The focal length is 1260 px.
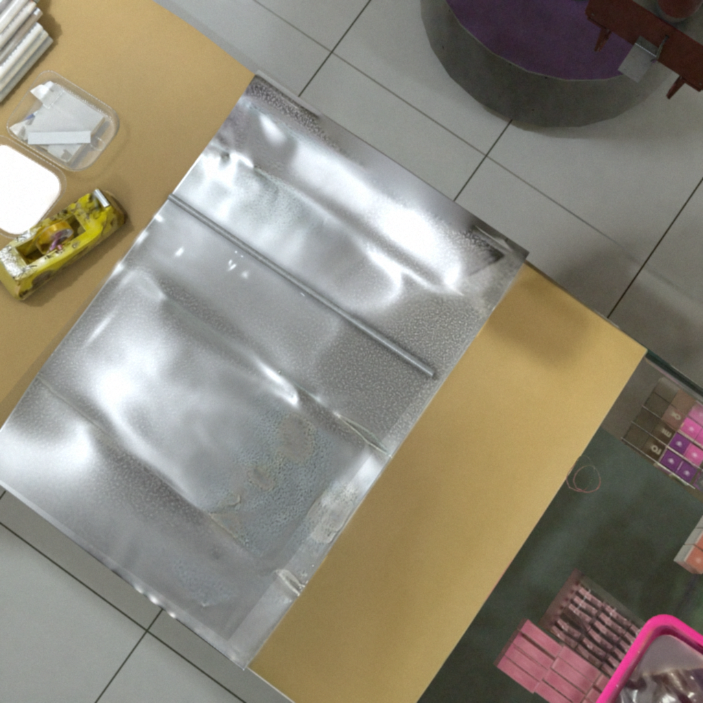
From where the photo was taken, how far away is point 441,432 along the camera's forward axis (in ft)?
5.32

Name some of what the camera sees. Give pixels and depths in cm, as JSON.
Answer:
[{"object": "yellow tape dispenser", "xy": [53, 241], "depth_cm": 161.0}, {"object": "thin grey rod", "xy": [364, 328], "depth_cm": 163.0}, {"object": "large silver-grey plastic sheet", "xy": [325, 200], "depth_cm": 166.7}]

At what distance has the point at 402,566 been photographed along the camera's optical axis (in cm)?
159.6

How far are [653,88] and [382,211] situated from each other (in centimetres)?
101.4

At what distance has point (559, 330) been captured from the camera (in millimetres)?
1643

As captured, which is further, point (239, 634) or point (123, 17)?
point (123, 17)

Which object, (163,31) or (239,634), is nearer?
(239,634)

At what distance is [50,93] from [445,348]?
2.051 feet

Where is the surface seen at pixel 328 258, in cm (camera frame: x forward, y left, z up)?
(165.6, 3.0, 12.2)

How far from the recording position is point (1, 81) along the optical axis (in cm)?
166.8

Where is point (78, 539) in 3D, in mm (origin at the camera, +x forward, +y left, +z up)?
(1600, 347, -240)

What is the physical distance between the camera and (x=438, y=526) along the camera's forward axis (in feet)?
5.26

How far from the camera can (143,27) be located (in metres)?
1.71

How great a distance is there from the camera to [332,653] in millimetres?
1580

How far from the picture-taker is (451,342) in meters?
1.64

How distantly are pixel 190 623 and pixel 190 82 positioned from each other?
0.71m

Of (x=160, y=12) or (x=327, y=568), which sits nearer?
(x=327, y=568)

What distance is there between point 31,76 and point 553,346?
787 mm
